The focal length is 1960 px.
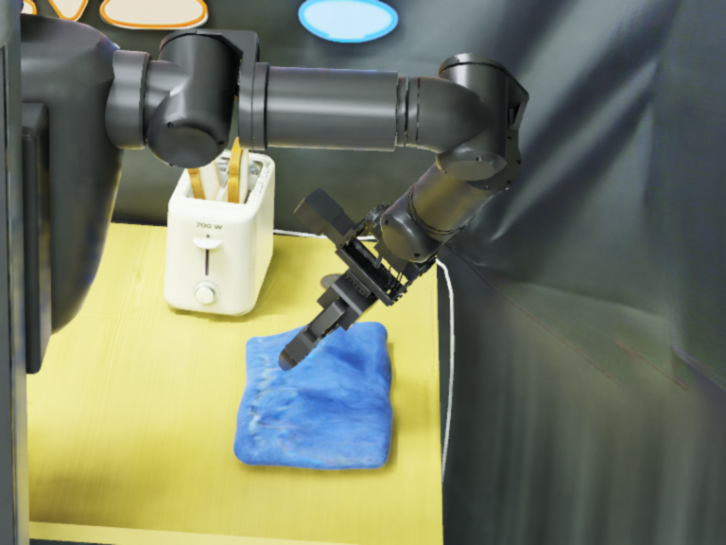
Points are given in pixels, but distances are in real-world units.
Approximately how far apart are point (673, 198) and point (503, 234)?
26.5cm

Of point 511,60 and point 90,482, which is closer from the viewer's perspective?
point 90,482

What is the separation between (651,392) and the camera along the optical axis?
121.55 inches

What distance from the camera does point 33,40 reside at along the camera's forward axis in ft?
6.703

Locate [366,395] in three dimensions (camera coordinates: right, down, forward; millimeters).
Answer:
(4, 163, 2592)

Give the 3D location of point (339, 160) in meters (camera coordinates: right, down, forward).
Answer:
(-0.035, -0.168, 2.938)

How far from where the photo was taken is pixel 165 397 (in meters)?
2.606

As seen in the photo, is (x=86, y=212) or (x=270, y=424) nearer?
(x=86, y=212)

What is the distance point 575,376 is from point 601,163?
15.73 inches

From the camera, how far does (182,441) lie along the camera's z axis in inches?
99.14

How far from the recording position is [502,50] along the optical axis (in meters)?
2.822

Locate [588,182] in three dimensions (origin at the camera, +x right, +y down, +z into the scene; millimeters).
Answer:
(335, -134, 2911)

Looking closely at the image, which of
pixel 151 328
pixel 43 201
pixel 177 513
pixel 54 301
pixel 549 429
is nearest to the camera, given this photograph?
pixel 43 201

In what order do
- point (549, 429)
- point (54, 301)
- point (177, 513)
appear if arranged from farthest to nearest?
point (549, 429) > point (177, 513) > point (54, 301)

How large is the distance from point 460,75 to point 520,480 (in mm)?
1280

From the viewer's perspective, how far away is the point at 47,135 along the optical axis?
6.558 ft

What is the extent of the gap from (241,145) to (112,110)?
5.56 inches

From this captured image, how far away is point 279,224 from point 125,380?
492mm

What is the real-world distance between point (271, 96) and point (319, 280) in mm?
892

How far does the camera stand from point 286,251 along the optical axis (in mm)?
2991

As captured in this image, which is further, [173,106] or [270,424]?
[270,424]

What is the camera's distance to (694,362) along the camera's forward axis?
3.008 metres

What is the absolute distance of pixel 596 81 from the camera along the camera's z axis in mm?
2824
